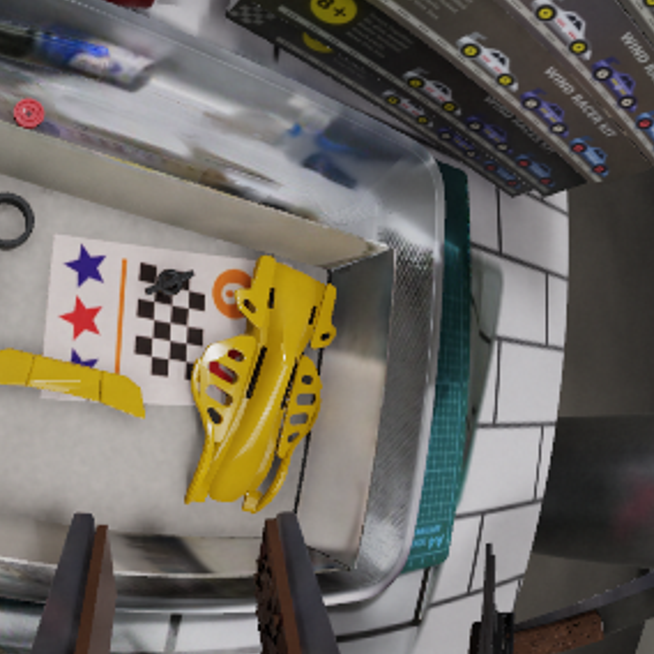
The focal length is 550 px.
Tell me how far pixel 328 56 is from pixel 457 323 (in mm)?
173

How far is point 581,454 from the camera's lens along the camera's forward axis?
1.669ft

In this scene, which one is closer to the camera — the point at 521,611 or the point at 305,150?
the point at 305,150

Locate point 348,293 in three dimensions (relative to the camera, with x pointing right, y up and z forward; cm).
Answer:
(1.0, 1.5, 25.8)

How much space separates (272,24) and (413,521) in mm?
257

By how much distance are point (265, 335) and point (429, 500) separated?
15.4cm

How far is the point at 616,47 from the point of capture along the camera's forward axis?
0.19 m

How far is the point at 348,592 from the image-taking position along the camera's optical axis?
0.760 feet

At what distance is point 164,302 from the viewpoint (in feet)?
0.70

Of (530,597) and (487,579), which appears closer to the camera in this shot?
(487,579)

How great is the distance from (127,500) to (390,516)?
4.80 inches

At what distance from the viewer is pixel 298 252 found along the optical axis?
24.6 cm

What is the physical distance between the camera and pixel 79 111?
0.20m

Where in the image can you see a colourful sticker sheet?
(157, 353)

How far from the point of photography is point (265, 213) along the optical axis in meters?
0.21

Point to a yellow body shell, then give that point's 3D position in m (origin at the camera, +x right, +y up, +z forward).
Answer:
(293,305), at (-0.014, 0.009, 0.236)

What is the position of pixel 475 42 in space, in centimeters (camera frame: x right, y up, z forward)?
(7.0, 11.5, 20.9)

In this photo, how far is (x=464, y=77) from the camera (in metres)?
0.24

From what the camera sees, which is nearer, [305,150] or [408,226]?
[305,150]
